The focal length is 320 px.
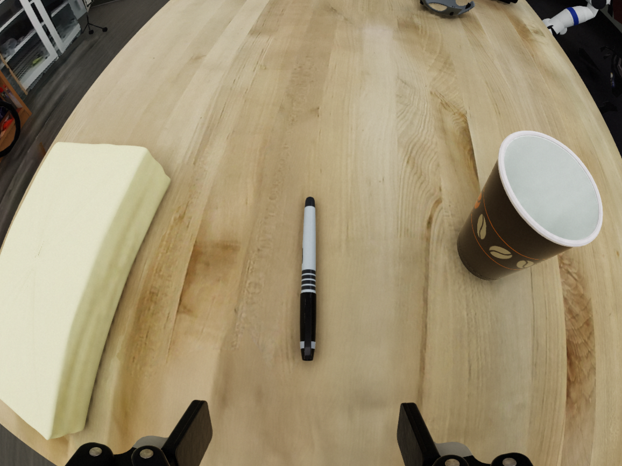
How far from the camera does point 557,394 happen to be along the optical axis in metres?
0.20

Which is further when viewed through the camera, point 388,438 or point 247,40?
point 247,40

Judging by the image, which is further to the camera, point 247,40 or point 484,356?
point 247,40

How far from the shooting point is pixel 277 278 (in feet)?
0.82

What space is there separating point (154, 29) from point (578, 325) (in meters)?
0.72

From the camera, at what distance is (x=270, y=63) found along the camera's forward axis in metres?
0.37

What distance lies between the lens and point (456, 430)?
7.62 inches

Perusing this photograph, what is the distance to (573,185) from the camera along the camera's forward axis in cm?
17.7

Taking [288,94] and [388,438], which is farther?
[288,94]

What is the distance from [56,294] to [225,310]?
0.452ft

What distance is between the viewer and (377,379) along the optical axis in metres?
0.21

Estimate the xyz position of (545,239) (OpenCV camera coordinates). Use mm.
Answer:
(133, 4, 150)

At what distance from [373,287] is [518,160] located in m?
0.15

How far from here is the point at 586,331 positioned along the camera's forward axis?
216 mm

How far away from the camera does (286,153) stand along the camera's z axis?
30.3cm

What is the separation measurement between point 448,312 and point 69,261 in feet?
0.99

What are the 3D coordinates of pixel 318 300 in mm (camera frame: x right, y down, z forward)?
(5, 51, 242)
